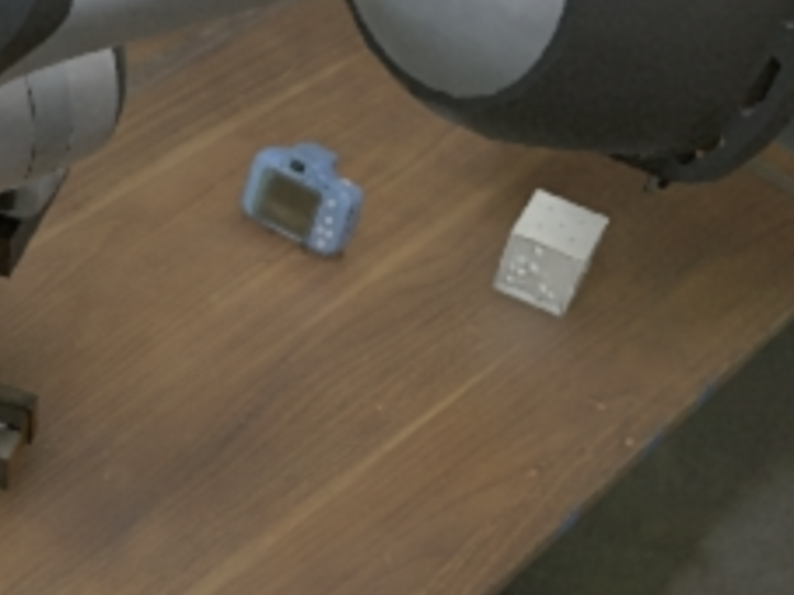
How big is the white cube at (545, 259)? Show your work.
Real span ~ 7.2 cm
Edges: (528, 300), (569, 203)
Span in the image = sqrt((569 - 528)**2 + (300 - 203)**2) = 105 px
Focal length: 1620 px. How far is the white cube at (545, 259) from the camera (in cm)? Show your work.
Depth = focal length * real span / span in the image = 1620 * 7.2 / 105 = 111.1 cm
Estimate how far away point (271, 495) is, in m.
0.992
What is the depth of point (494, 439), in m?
1.044
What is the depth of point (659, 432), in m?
1.068
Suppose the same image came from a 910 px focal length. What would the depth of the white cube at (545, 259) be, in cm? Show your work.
Depth = focal length * real span / span in the image = 910 * 7.2 / 105 = 62.4 cm
